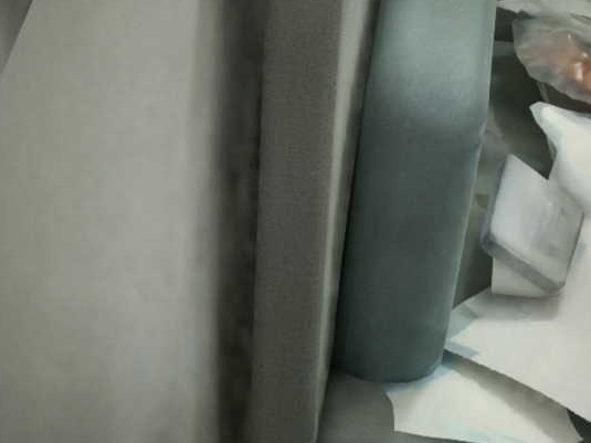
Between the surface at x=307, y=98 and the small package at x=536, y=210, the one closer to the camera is the surface at x=307, y=98.
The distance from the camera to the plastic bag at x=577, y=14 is 6.5 feet.
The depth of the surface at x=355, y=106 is 5.6 feet.
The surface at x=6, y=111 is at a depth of 2.5 feet.
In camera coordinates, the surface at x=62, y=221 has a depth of 3.0 feet.
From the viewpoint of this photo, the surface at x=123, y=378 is 3.7 feet away.
